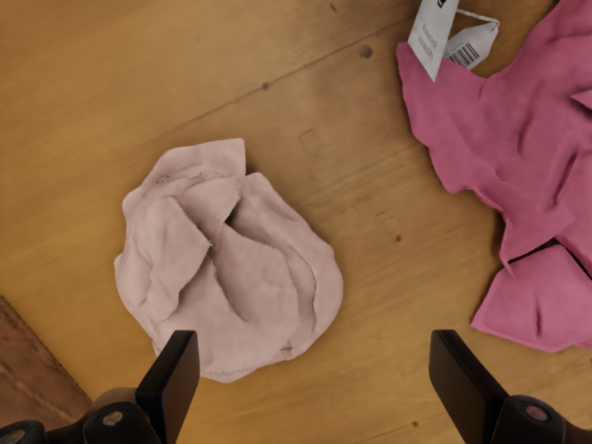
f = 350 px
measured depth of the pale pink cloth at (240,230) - 22 cm
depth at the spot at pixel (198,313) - 22 cm
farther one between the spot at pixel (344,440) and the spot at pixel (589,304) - The spot at pixel (344,440)
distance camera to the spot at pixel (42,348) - 29 cm
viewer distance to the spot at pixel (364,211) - 26 cm
